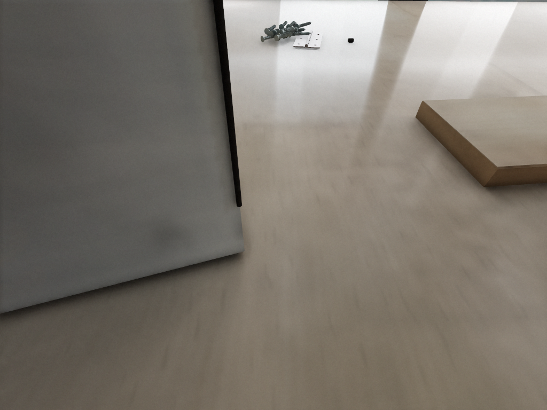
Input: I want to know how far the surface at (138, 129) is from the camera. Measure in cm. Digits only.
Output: 6.7
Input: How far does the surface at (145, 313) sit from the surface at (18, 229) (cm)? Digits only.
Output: 4.9
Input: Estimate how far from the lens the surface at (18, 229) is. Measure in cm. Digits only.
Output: 7.6
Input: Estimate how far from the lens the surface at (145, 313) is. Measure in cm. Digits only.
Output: 10.1
